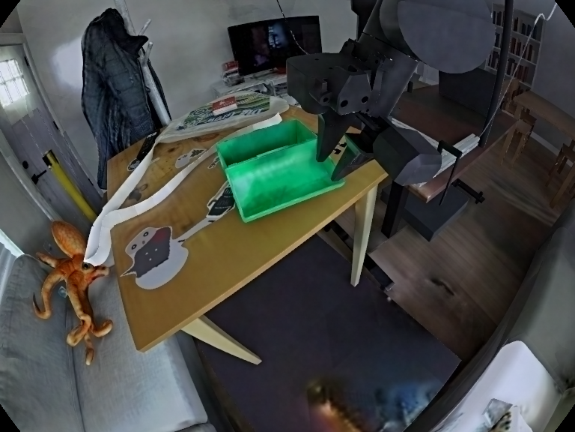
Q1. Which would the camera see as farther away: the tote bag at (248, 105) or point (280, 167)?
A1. tote bag at (248, 105)

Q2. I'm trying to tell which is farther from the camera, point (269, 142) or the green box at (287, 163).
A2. point (269, 142)

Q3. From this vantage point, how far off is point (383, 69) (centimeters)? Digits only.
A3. 15.0

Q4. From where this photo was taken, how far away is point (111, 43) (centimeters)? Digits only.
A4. 46.1

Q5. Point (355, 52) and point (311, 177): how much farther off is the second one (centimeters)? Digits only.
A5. 15.7

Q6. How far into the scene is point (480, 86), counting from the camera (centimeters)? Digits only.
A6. 79.1

